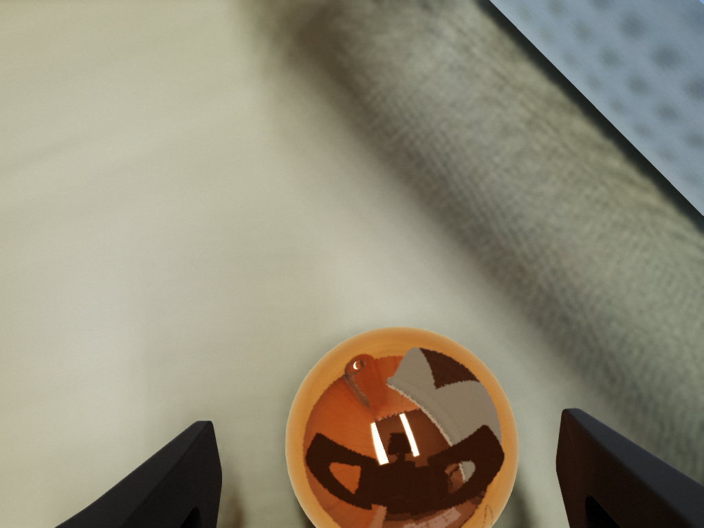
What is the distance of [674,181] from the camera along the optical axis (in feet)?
0.482

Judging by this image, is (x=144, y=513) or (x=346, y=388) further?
(x=346, y=388)

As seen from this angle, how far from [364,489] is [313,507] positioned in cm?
1.3

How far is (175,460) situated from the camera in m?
0.092

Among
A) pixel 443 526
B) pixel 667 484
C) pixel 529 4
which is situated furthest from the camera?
pixel 529 4

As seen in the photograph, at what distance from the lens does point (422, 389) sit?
0.108 metres

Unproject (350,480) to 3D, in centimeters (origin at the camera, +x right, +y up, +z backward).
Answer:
(0.0, -3.7, -10.6)

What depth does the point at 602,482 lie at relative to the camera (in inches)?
3.59

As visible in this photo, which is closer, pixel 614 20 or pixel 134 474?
pixel 134 474

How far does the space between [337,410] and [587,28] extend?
0.290 ft

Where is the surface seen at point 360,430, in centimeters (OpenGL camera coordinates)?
(0.1, -2.8, -10.6)

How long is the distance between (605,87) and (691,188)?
30 millimetres

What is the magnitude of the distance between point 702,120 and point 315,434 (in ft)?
0.293

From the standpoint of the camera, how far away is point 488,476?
0.354 ft

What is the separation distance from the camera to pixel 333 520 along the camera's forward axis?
0.110m

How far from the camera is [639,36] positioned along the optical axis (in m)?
0.108

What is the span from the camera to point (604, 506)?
0.091 metres
